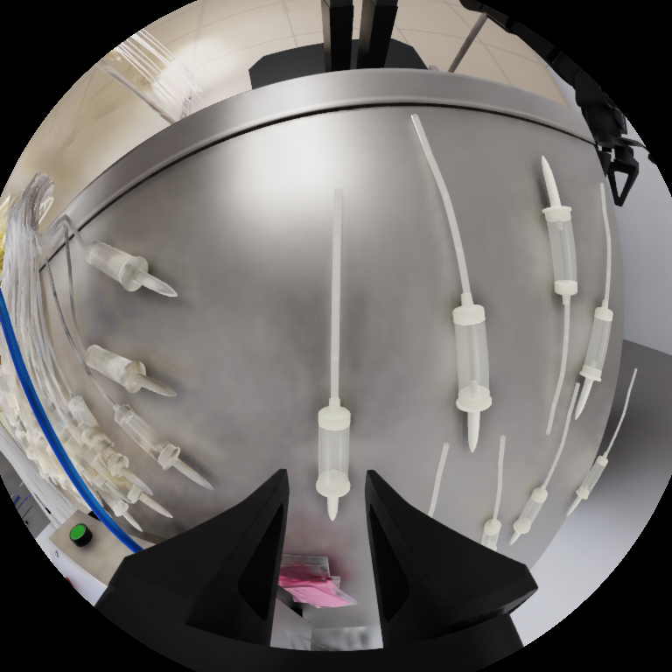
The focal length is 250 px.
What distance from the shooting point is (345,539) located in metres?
0.137

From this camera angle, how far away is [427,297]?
102 mm

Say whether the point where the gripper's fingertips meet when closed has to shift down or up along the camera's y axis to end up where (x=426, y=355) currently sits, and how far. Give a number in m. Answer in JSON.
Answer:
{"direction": "up", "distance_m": 0.052}

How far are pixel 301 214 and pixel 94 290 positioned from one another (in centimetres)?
13.7

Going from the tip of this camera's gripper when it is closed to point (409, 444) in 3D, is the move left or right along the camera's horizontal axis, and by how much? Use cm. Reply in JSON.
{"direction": "right", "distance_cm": 4.2}

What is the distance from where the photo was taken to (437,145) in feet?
0.285

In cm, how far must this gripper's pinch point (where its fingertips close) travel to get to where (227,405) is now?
6.1

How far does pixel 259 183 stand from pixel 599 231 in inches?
8.34

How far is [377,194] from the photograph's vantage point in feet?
0.306

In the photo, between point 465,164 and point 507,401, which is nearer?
point 465,164

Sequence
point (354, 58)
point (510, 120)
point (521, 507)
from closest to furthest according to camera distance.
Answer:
point (510, 120), point (521, 507), point (354, 58)

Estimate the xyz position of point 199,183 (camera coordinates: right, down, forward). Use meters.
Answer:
(-0.065, -0.073, 0.091)

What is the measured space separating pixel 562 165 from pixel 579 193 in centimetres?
2.1

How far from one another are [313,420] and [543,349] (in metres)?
0.132

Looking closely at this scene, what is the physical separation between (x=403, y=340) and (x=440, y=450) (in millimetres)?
68

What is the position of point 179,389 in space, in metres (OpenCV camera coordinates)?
(-0.083, 0.029, 0.113)

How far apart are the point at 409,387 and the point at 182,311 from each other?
0.373 ft

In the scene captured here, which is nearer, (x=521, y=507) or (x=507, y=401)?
(x=507, y=401)

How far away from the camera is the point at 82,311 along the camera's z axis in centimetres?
10.4

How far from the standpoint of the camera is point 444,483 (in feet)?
0.411

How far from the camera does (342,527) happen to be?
0.438 ft

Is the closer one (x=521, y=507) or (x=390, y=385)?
(x=390, y=385)

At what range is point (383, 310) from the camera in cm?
10.4

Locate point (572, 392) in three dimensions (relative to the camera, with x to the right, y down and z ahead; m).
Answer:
(0.161, 0.038, 0.113)

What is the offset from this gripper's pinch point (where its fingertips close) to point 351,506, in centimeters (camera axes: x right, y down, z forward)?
(1.3, 4.3, 3.5)

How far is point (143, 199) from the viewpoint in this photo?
91 millimetres

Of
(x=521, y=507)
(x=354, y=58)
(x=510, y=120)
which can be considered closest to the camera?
(x=510, y=120)
